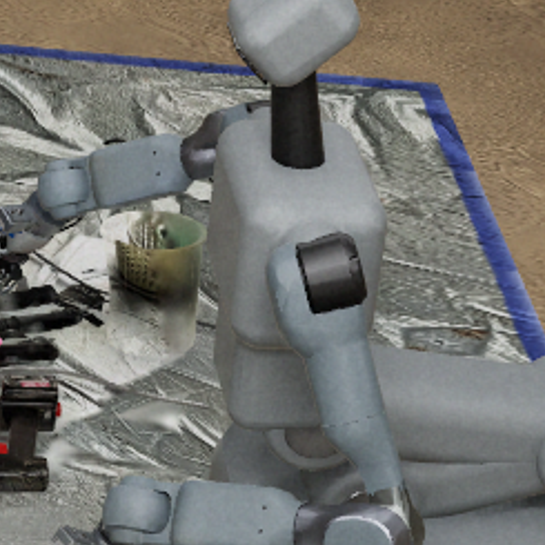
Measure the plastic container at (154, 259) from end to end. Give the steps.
Actual size ≈ 26.0 cm
Endpoints: (153, 211), (153, 357)
Size in the image = 357 − 211 = 146 px
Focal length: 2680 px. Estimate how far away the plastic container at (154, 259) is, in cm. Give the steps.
Depth = focal length × actual size ÷ size in the image = 2680 × 26.0 ÷ 146 = 477.3 cm
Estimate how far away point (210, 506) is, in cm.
357.3
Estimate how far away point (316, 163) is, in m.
3.600
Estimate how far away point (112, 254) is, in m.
4.626
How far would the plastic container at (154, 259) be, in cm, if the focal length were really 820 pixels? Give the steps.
Depth = focal length × actual size ÷ size in the image = 820 × 26.0 ÷ 146 = 146.0 cm
